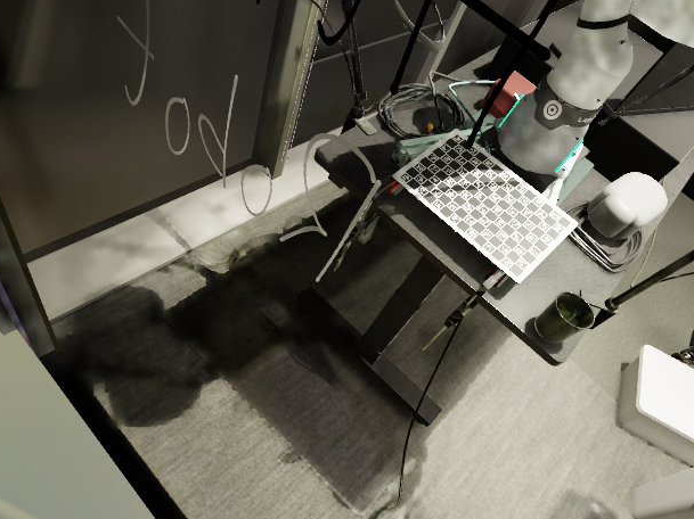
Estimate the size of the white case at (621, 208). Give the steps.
True span ≈ 15.8 cm
Edge pixels: (596, 228), (657, 182)
Span in the image = sqrt((657 - 596)^2 + (228 - 182)^2) = 76 px
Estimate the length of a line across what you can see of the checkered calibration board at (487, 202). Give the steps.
True span ≈ 30.1 cm
Edge pixels: (425, 150), (549, 254)
Span in the image = sqrt((549 - 425)^2 + (254 - 150)^2) = 162 px
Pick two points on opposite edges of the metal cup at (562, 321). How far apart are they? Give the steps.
True span ≈ 9.1 cm
Edge pixels: (544, 340), (584, 300)
Span in the image = sqrt((584 - 544)^2 + (340 - 300)^2) = 57 px
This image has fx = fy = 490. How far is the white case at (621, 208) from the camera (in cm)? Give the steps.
Distance from the camera = focal length * true span / span in the image = 490 * 15.8 / 76 = 101.9 cm
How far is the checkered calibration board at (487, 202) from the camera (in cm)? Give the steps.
Distance from the camera = focal length * true span / span in the image = 490 * 30.1 / 162 = 91.0 cm
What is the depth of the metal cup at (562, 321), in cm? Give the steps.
Distance from the camera = focal length * true span / span in the image = 490 * 9.1 / 57 = 78.2 cm
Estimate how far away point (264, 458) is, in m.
1.394
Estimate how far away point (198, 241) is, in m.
1.710
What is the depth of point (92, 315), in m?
1.493
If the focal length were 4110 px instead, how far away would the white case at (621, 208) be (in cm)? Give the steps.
Distance from the camera = focal length * true span / span in the image = 4110 * 15.8 / 76 = 854.4 cm
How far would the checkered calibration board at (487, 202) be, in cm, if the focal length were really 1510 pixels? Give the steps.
Distance from the camera = focal length * true span / span in the image = 1510 * 30.1 / 162 = 280.6 cm
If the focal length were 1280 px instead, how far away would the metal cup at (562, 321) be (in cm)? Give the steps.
Distance from the camera = focal length * true span / span in the image = 1280 * 9.1 / 57 = 204.4 cm
